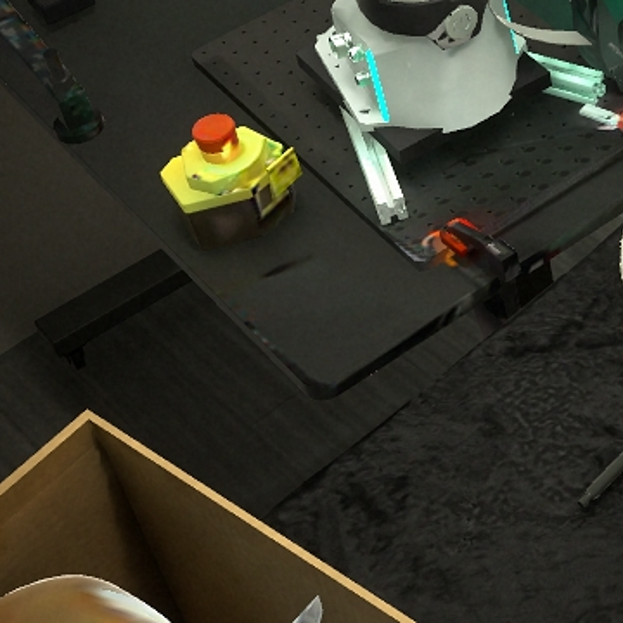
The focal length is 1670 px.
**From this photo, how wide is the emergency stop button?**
The true width of the emergency stop button is 0.11 m.

